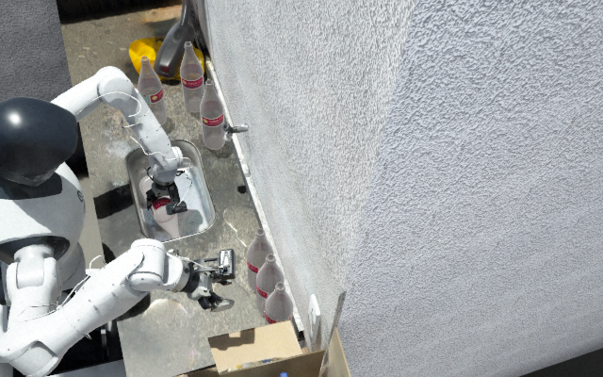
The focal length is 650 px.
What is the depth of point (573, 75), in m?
1.041
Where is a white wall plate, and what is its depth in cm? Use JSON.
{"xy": [312, 328], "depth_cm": 177.9}
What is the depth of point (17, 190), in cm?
166.7
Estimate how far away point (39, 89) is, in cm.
335.9
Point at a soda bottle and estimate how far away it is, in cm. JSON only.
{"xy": [215, 108], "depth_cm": 225.1}
